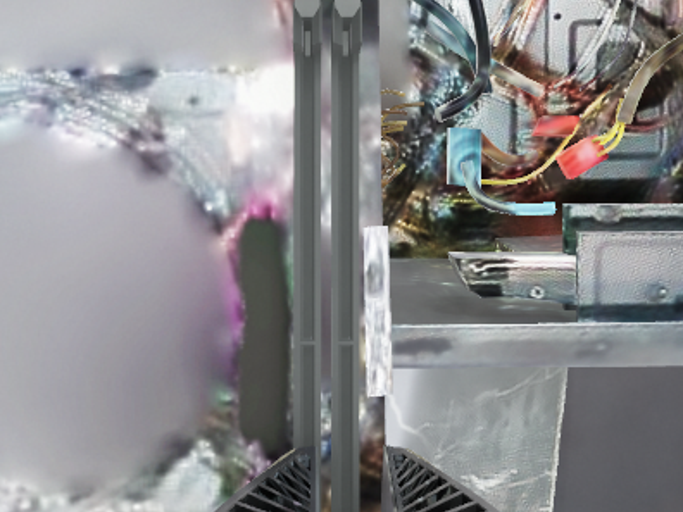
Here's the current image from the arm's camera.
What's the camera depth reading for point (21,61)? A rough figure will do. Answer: 8in.
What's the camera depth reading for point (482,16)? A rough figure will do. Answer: 14in.
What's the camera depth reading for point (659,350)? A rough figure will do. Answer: 10in.
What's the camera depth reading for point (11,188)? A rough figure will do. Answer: 8in.
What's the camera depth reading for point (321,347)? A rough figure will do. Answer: 8in.
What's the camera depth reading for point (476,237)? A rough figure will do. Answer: 17in.
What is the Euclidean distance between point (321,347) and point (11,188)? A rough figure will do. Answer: 4in.
